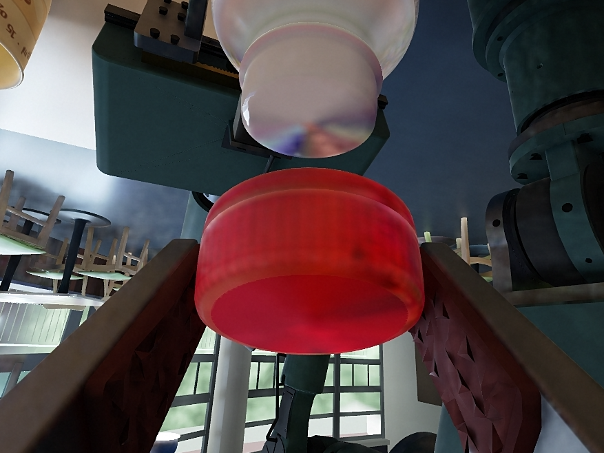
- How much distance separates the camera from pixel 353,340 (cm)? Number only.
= 6.9
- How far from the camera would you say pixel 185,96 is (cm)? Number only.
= 16.6
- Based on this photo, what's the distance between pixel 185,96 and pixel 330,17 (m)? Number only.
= 0.103
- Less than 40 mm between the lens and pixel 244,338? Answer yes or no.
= no
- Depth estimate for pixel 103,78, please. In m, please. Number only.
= 0.157
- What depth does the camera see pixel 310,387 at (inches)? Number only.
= 20.0
